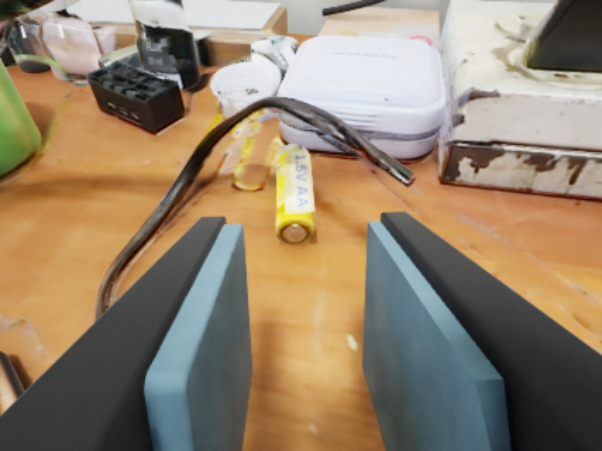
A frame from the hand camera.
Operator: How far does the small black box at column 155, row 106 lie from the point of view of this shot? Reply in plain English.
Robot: The image puts the small black box at column 155, row 106 at a depth of 18.3 centimeters.
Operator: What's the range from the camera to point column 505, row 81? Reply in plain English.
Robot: Along the camera's viewing axis, point column 505, row 81 is 14.0 centimeters out.
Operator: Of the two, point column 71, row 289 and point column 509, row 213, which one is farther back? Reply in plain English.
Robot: As for point column 71, row 289 and point column 509, row 213, the farther away is point column 509, row 213.
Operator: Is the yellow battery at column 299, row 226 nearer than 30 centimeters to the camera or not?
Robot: Yes.
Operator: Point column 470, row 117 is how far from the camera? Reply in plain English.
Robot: Along the camera's viewing axis, point column 470, row 117 is 14.2 centimeters out.
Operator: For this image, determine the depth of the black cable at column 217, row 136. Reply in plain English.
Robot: The camera's distance to the black cable at column 217, row 136 comes out to 14.6 centimeters.
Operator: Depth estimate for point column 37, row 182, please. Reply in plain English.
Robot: The distance from the camera to point column 37, row 182 is 16.7 centimeters.
